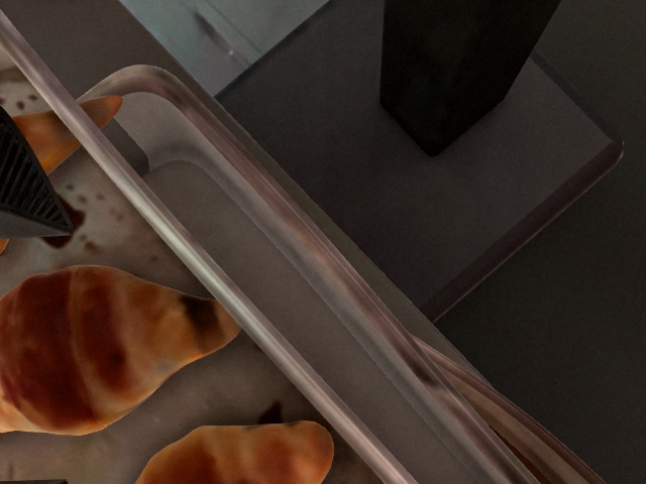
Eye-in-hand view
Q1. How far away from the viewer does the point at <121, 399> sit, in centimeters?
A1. 19.7 centimeters.

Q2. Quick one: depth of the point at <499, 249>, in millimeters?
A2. 1104 millimeters.

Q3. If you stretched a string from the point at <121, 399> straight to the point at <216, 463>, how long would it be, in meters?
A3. 0.035 meters.

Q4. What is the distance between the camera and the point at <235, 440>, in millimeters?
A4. 197 millimeters.

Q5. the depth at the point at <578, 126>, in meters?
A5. 1.119 meters.

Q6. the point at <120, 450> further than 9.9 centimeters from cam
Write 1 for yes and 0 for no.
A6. 1

